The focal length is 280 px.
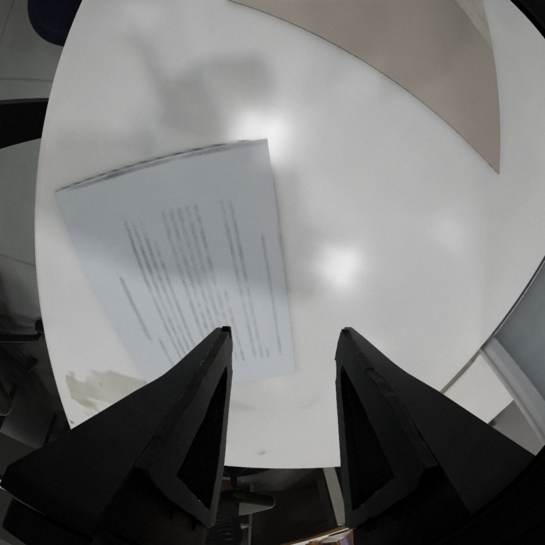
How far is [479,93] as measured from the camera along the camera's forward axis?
141mm

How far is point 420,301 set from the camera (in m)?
0.239

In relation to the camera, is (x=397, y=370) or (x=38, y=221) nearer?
(x=397, y=370)

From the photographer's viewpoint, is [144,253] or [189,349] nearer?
[144,253]

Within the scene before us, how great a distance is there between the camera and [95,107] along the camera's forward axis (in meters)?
0.128

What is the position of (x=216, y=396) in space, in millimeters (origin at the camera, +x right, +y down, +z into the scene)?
(-18, 40, 84)

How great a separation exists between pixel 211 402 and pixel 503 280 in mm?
326

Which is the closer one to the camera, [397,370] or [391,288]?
[397,370]

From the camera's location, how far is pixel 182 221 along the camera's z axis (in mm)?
173

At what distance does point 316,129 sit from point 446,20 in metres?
0.134

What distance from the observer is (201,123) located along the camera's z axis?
14.5 centimetres

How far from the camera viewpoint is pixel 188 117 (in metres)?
0.143

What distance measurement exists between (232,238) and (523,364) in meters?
0.366

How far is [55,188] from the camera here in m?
0.148

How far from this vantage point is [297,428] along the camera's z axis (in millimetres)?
331

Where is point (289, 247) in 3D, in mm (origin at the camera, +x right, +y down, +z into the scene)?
(12, -17, 195)

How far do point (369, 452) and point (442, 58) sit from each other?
0.225 meters
